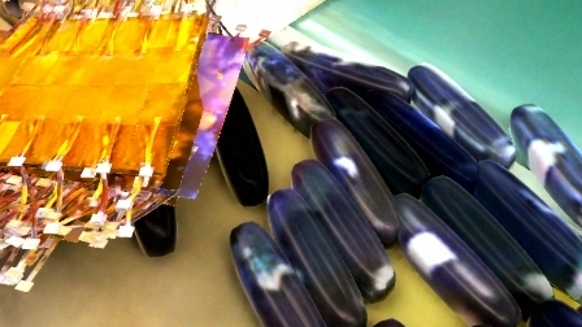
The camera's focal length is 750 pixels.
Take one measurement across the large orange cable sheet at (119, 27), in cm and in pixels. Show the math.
Actual size ≈ 11.2 cm
Edge pixels: (43, 27), (202, 27)
Size in pixels = 202 - 43 = 159 px
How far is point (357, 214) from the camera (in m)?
0.453
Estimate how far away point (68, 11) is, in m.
0.527
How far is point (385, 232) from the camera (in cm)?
44.8
